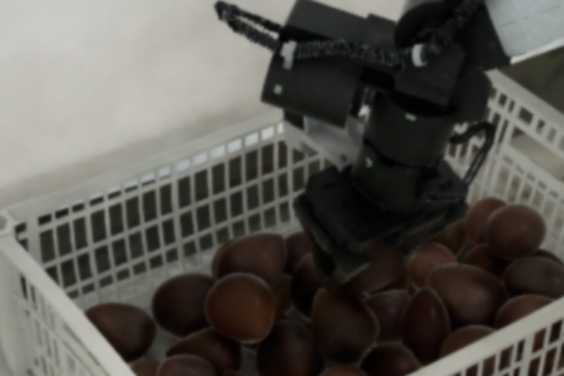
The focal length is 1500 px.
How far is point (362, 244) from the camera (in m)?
1.018
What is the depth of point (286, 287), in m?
1.186
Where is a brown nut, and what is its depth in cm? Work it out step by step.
Location: (502, 232)
Edges: (485, 231), (546, 231)
Apparent span = 546 − 485 = 61 px
Real span ≈ 4.8 cm
Distance = focal length × real span ÷ apparent span = 1500 × 4.8 ÷ 61 = 118.0 cm
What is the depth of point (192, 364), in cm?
107.9
